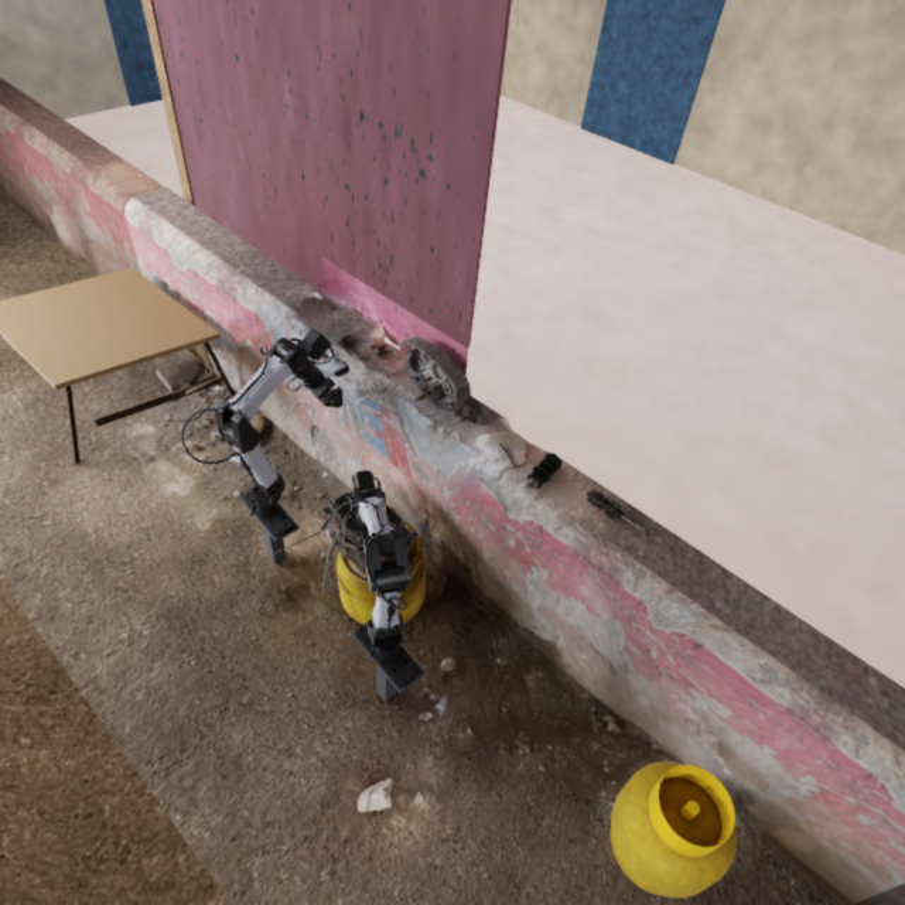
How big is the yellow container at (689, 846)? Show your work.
Real size: about 30.1 cm
Opposite edges: (610, 830), (734, 830)
Size in pixels = 734 - 610 = 124 px
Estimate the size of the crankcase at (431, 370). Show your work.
Real size: about 27.2 cm
Opposite edges: (401, 340), (465, 404)
Size in pixels = sqrt((465 - 401)^2 + (404 - 340)^2) = 91 px
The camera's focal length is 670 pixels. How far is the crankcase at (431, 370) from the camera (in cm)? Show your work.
Depth = focal length * real size / size in pixels = 670 * 27.2 / 91 = 200.3 cm
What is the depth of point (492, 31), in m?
1.349
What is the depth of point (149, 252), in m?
2.664
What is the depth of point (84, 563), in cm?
216.7
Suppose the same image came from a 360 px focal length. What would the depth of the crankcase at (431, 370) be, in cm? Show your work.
Depth = focal length * real size / size in pixels = 360 * 27.2 / 91 = 107.6 cm
